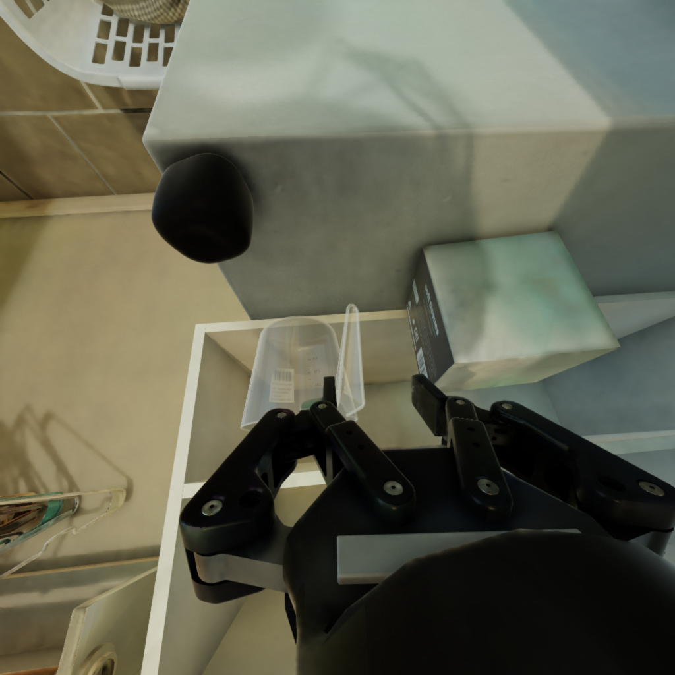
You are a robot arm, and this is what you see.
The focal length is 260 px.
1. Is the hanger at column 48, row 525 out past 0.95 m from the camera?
no
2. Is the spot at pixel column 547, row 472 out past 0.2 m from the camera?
no
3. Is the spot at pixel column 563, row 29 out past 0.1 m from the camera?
yes
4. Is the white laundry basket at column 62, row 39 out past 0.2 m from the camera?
yes
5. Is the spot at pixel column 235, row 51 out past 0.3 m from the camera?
no
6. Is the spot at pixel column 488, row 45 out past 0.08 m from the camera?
yes
